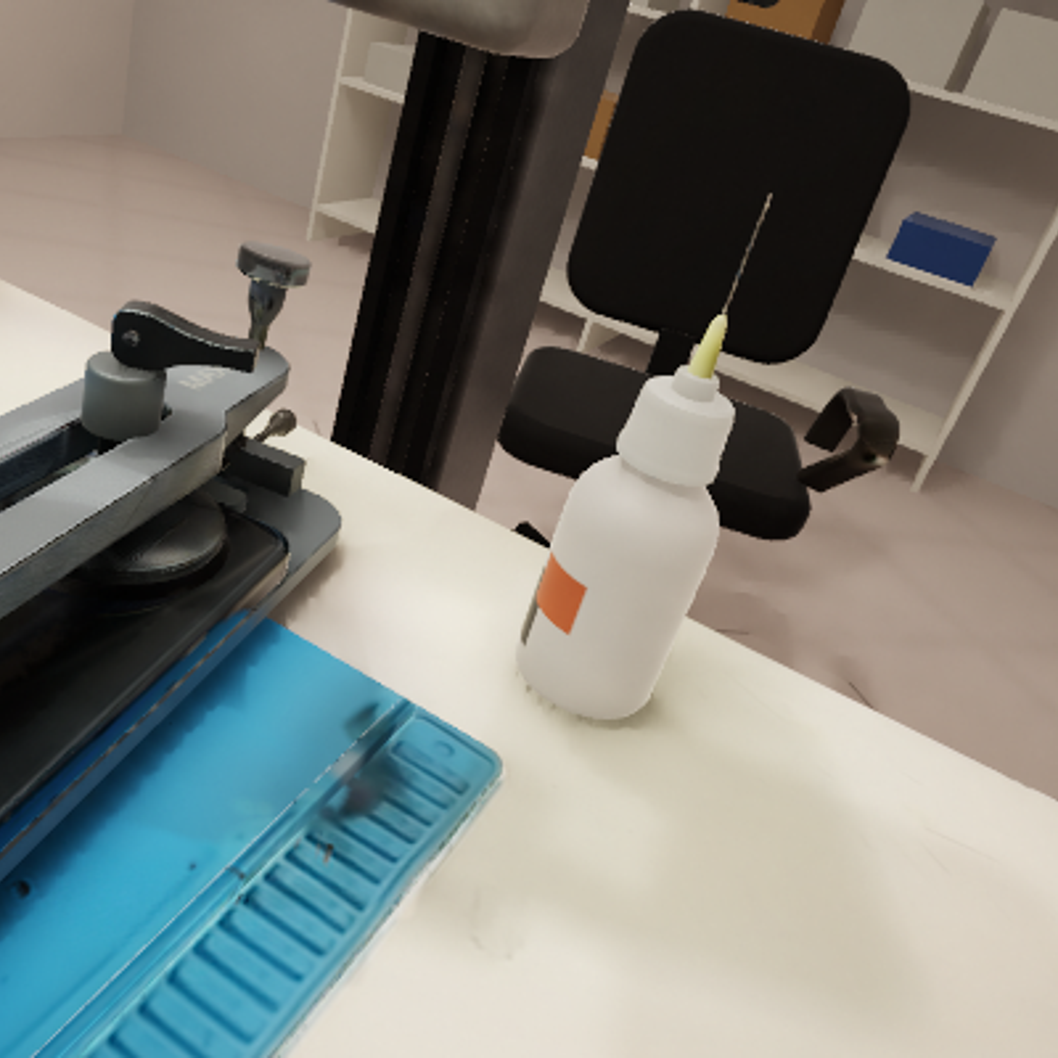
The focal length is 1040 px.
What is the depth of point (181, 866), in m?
0.186
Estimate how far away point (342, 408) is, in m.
0.804
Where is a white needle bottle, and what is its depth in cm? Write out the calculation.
Position in the image: (601, 580)
Opposite edges: (545, 565), (684, 617)
Size in pixels = sqrt((684 - 545)^2 + (617 - 565)^2) = 148 px
Real size: about 3.4 cm
Depth = focal length * real size / size in pixels = 1040 * 3.4 / 148 = 23.9 cm
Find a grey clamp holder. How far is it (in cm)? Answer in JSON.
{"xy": [125, 527], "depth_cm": 20.8}
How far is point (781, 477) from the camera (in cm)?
147.9
